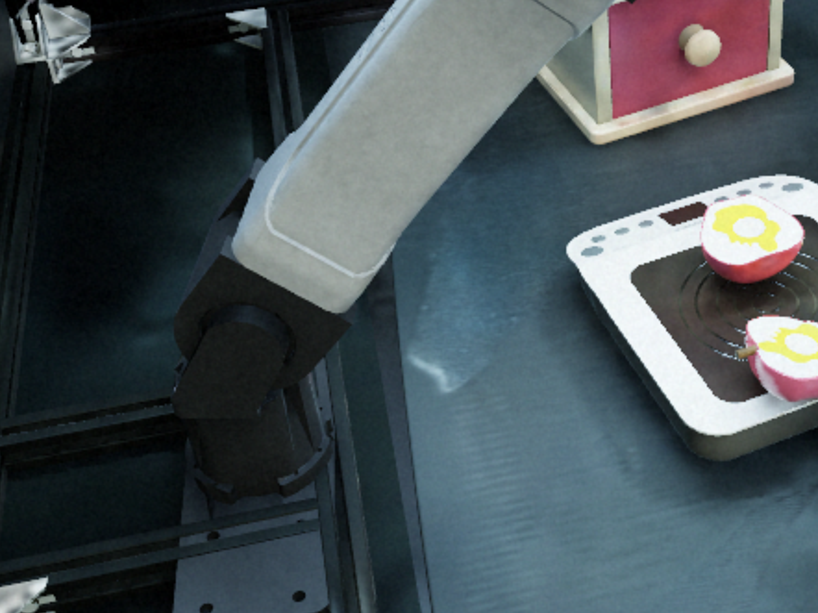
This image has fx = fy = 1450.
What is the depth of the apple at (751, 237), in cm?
76.8
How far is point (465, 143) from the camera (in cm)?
55.8
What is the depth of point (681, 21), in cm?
90.5
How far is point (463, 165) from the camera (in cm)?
91.1
